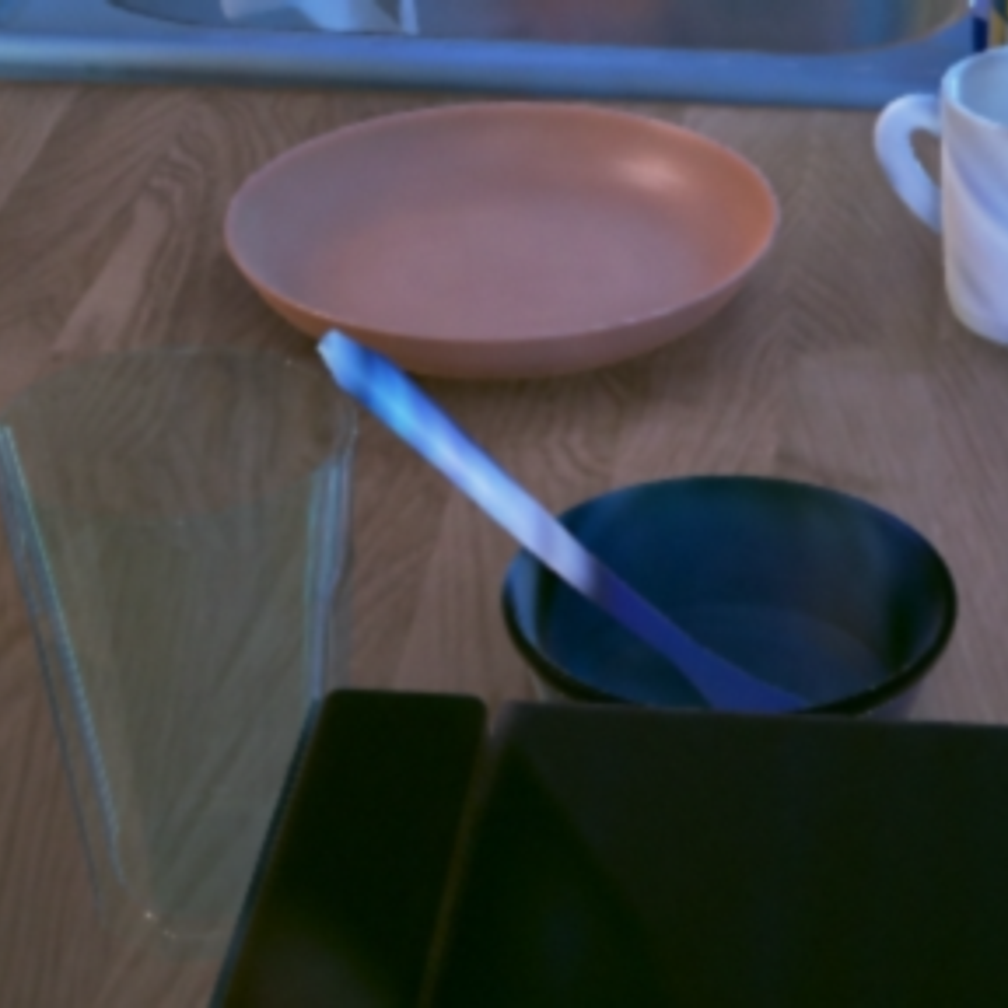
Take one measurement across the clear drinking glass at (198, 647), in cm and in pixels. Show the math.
True span: about 7.4 cm
Edges: (46, 685), (353, 610)
Apparent span = sqrt((353 - 46)^2 + (685 - 610)^2) = 316 px
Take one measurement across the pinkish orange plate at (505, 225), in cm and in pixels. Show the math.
True span: about 19.1 cm
Edges: (224, 239), (772, 239)
Apparent span = 772 - 224 = 548 px
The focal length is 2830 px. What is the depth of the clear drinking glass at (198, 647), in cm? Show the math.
Distance = focal length * true span / apparent span = 2830 * 7.4 / 316 = 66.3 cm
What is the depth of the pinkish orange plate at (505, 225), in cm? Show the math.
Distance = focal length * true span / apparent span = 2830 * 19.1 / 548 = 98.6 cm
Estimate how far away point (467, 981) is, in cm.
32.1
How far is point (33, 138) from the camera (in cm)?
113.0
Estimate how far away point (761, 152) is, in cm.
110.6
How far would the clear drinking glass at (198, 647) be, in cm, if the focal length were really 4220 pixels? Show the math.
Distance = focal length * true span / apparent span = 4220 * 7.4 / 316 = 98.8 cm
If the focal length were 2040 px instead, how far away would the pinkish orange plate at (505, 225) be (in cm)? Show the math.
Distance = focal length * true span / apparent span = 2040 * 19.1 / 548 = 71.1 cm
